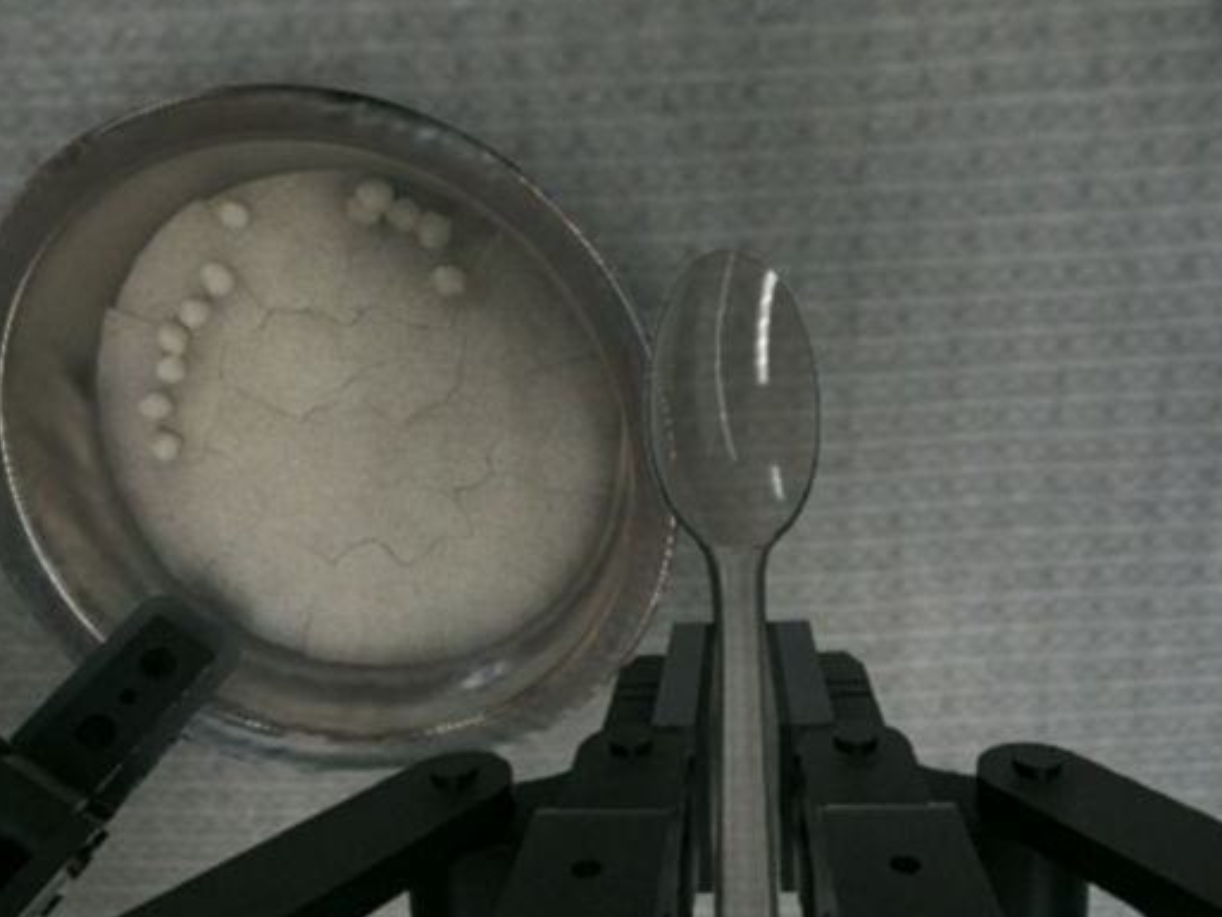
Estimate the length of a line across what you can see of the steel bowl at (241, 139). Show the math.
True span ≈ 13.5 cm
Edge pixels: (261, 83), (360, 776)
Span in the image = sqrt((360 - 261)^2 + (776 - 83)^2) = 700 px
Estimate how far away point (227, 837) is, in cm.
27.1
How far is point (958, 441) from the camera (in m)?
0.233
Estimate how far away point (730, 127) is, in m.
0.213
